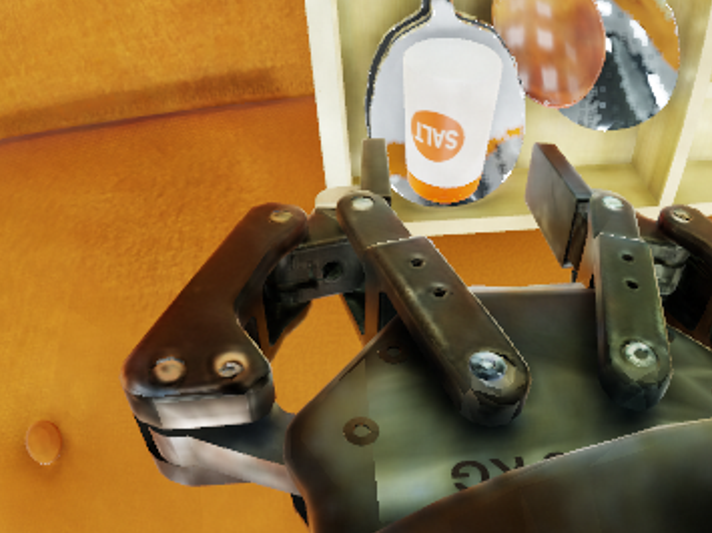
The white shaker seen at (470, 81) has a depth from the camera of 158 mm.
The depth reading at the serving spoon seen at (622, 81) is 200 mm.
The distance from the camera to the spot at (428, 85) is 163 mm.
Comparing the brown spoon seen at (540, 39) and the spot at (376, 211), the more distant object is the brown spoon seen at (540, 39).
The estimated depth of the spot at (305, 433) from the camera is 75 mm.
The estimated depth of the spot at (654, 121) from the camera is 211 mm.
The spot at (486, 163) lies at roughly 217 mm from the camera.
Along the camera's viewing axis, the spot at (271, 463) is 79 mm out.
